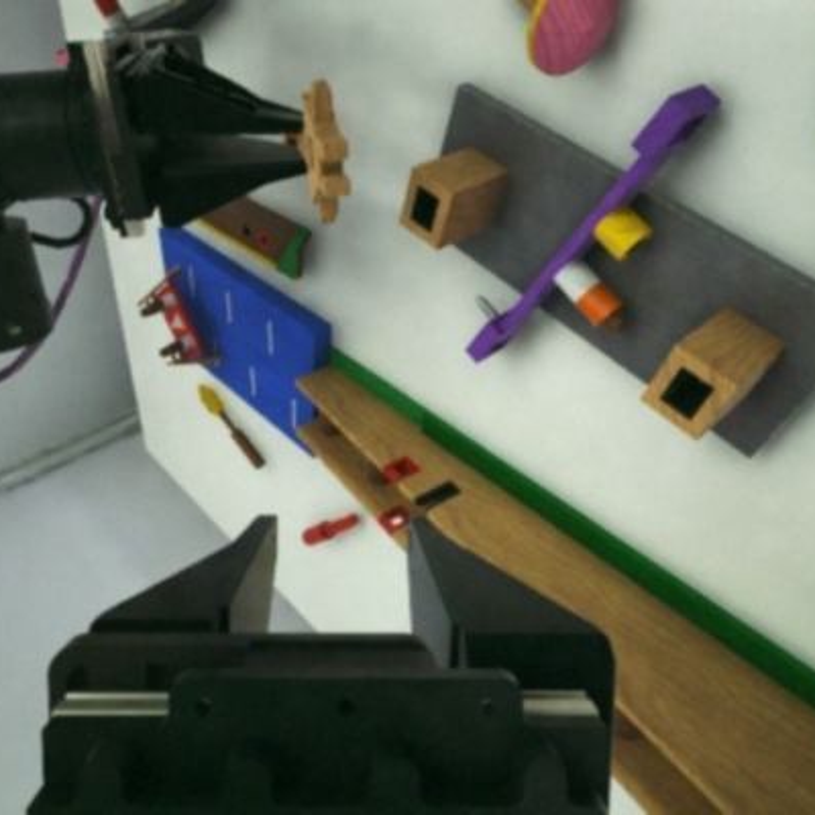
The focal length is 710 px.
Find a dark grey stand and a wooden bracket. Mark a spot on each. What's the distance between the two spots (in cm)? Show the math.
Dark grey stand: pixel (703, 331), depth ≈ 26.8 cm
Wooden bracket: pixel (324, 178), depth ≈ 27.2 cm
Offset in the image plane ≈ 15.6 cm
Depth offset = 27.2 − 26.8 = 0.4 cm
Straight-line distance = √(offset in the image plane² + depth offset²) = √(15.6² + 0.4²) = 15.6 cm
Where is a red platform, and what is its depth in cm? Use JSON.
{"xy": [186, 343], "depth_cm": 60.0}
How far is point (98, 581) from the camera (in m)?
0.829
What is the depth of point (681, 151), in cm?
27.9
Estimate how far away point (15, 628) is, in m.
0.778
